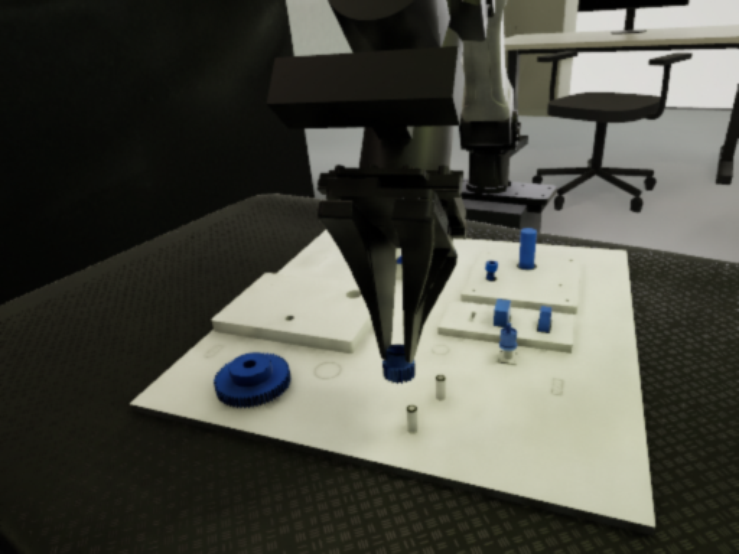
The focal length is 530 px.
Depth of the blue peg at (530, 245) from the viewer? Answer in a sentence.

The camera is separated from the blue peg at (530, 245) by 22.1in.

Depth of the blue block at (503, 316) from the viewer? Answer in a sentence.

The camera is separated from the blue block at (503, 316) by 18.6in.

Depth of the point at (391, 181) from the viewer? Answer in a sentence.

The camera is separated from the point at (391, 181) by 11.3in.

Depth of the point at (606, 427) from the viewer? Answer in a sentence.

The camera is separated from the point at (606, 427) by 14.6in.

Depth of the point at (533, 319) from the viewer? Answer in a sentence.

The camera is separated from the point at (533, 319) by 19.1in.

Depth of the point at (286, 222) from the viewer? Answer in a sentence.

The camera is separated from the point at (286, 222) by 31.7in.

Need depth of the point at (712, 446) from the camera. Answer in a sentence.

The distance between the lens and the point at (712, 446) is 14.1in.

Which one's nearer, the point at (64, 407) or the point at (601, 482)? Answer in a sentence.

Of the point at (64, 407) and the point at (601, 482), the camera is closer to the point at (601, 482).

